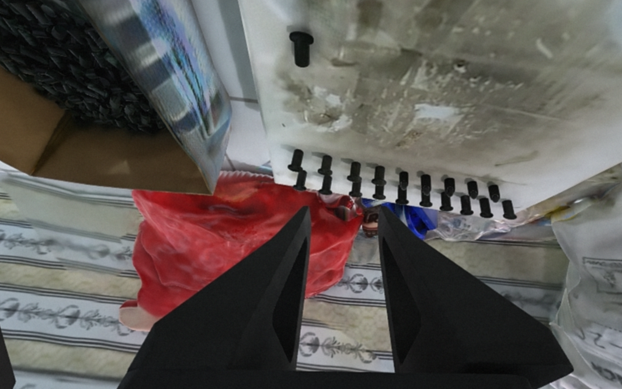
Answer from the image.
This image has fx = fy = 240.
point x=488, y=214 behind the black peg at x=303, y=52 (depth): 9.5 centimeters
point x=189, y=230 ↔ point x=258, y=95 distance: 36.4 centimeters
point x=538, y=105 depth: 14.7 centimeters
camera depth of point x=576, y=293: 32.2 centimeters
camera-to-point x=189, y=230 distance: 47.0 centimeters
